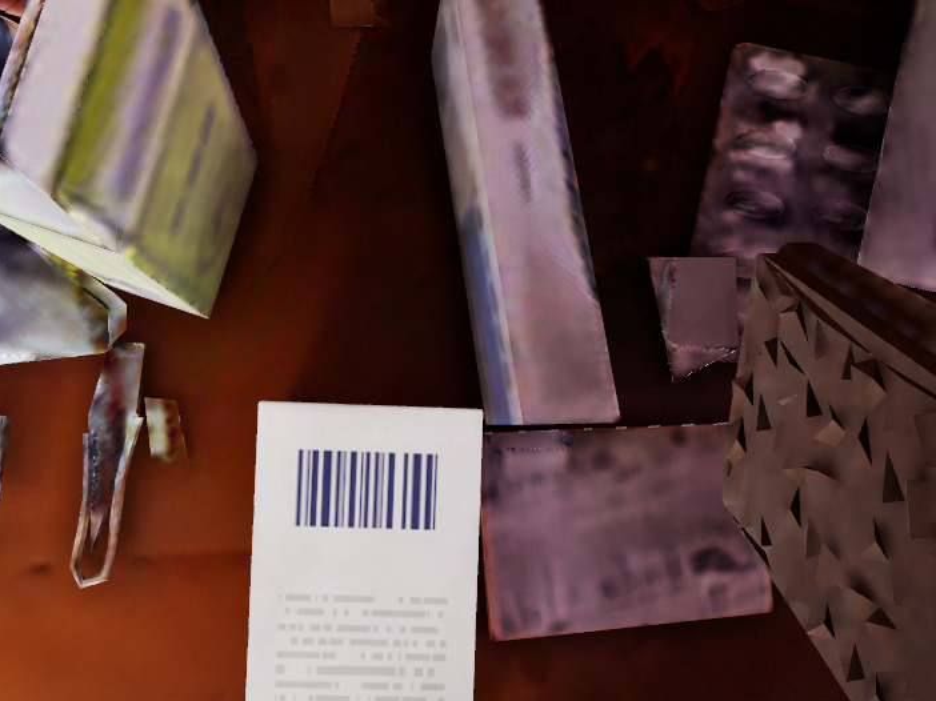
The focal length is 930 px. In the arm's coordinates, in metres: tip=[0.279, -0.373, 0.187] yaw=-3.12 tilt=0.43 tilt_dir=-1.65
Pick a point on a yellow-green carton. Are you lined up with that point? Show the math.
Yellow-green carton: at (142, 212)
Going straight down, the gripper lands at: (360, 406)
Gap right in the image ≈ -0.038 m
Gap up in the image ≈ 0.034 m
Image right, in the arm's axes = (cos(yaw), sin(yaw)) = (cos(-3.12), sin(-3.12)) = (-1.000, -0.022)
Image up, in the arm's axes = (-sin(yaw), cos(yaw)) = (0.022, -1.000)
Move = gap right × image right + gap up × image up = -0.038 × (-1.000, -0.022) + 0.034 × (0.022, -1.000) = (0.039, -0.033) m
New position = tip + move = (0.279, -0.373) + (0.039, -0.033) = (0.318, -0.406) m
Length of the move = √(0.039² + (-0.033)²) = 0.051 m
Lined up (within 0.02 m)? 0.051 ≥ 0.02, so no
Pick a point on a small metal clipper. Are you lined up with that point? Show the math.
Small metal clipper: at (116, 417)
Going straight down, the gripper lands at: (360, 406)
Gap right in the image ≈ -0.065 m
Gap up in the image ≈ -0.003 m
Image right, in the arm's axes = (cos(yaw), sin(yaw)) = (cos(-3.12), sin(-3.12)) = (-1.000, -0.022)
Image up, in the arm's axes = (-sin(yaw), cos(yaw)) = (0.022, -1.000)
Move = gap right × image right + gap up × image up = -0.065 × (-1.000, -0.022) + (-0.003) × (0.022, -1.000) = (0.065, 0.004) m
New position = tip + move = (0.279, -0.373) + (0.065, 0.004) = (0.344, -0.369) m
Length of the move = √(0.065² + 0.004²) = 0.065 m
Lined up (within 0.02 m)? 0.065 ≥ 0.02, so no
